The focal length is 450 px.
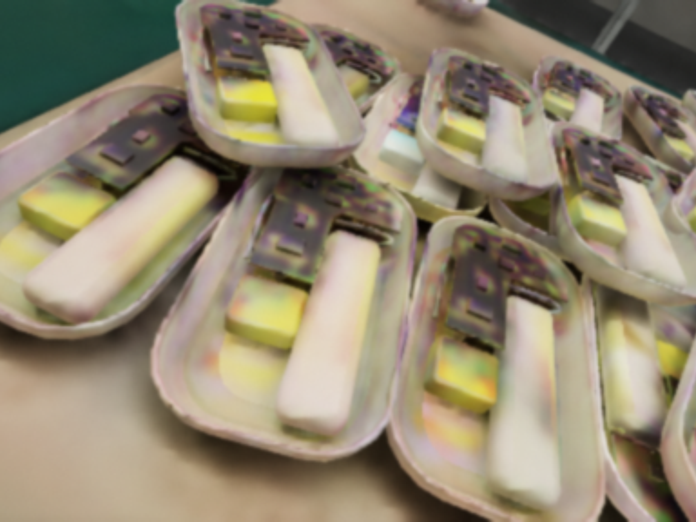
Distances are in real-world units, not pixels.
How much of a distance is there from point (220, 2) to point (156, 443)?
152 millimetres

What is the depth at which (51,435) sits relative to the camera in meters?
0.09

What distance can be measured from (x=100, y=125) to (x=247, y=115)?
0.04 metres

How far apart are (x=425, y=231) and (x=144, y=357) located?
0.311ft

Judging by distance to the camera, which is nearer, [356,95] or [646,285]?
[646,285]

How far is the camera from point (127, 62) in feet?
0.59

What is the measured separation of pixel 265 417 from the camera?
0.318 feet

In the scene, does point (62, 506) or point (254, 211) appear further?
point (254, 211)

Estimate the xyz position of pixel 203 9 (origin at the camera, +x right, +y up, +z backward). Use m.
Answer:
(-0.051, 0.089, -0.162)

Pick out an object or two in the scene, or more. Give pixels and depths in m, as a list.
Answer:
- casing (13, 229): 0.110 m

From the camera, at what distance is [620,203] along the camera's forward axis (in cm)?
15.5

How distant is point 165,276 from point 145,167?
0.04 meters

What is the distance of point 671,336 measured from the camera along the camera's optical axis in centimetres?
15.0

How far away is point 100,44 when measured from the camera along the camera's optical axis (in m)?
0.18

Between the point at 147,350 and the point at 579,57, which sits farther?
the point at 579,57

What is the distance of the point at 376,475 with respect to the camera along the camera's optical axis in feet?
0.32

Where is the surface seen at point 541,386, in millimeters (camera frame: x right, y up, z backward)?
(48, -31, -110)

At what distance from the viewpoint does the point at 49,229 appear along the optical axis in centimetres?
11.0
